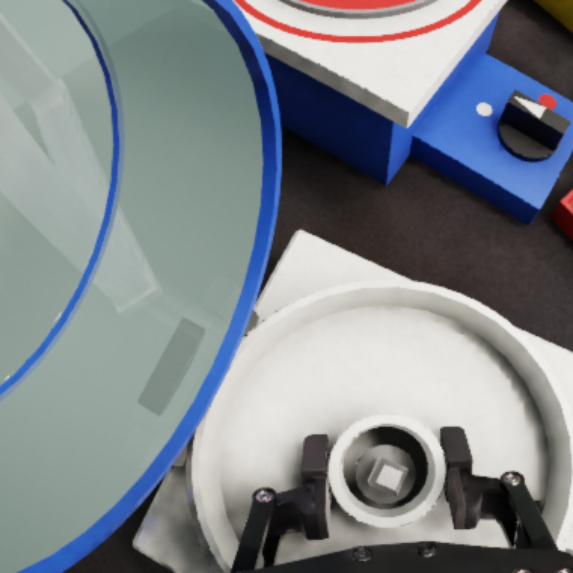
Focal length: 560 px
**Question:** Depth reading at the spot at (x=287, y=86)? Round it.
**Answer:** 27 centimetres

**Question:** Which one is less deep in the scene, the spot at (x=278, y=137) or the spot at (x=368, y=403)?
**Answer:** The spot at (x=278, y=137)

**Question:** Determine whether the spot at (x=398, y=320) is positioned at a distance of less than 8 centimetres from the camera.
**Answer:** No

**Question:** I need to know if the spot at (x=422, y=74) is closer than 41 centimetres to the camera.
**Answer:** Yes

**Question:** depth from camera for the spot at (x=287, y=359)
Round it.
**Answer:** 20 centimetres

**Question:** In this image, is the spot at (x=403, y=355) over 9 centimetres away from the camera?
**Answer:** Yes

